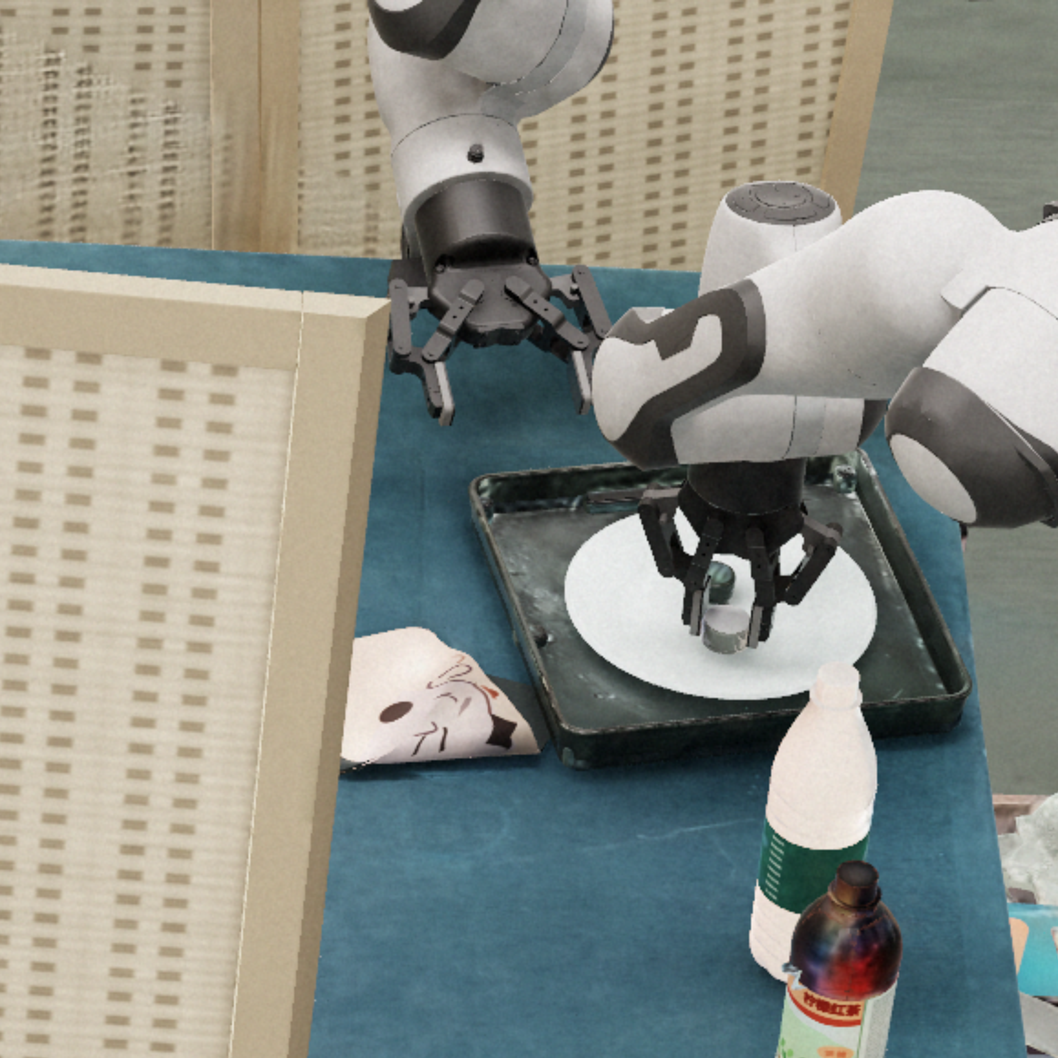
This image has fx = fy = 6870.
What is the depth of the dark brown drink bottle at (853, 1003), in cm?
414.8
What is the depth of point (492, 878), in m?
4.320
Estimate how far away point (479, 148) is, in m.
4.522
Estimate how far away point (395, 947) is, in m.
4.260
